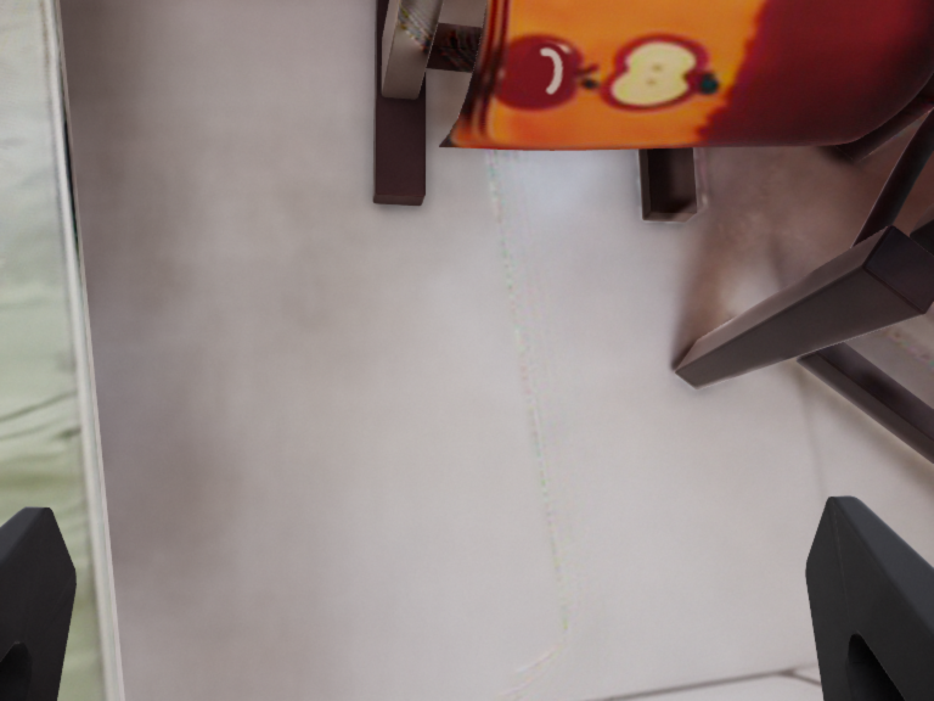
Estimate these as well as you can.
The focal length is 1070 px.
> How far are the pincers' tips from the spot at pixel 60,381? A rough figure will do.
The spot at pixel 60,381 is 37 centimeters away.
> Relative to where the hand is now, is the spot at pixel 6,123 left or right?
Left, no doubt.
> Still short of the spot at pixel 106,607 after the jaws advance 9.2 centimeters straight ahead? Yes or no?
yes
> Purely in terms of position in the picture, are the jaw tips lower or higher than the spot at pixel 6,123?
In the picture, the jaw tips appear lower than the spot at pixel 6,123.
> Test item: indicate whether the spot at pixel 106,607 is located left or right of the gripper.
Left, as far as I can tell.
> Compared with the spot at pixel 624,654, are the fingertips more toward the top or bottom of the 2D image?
The fingertips are nearer the top of the 2D image than the spot at pixel 624,654.
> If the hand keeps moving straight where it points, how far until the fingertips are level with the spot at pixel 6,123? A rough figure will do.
Looks like 34 centimeters.
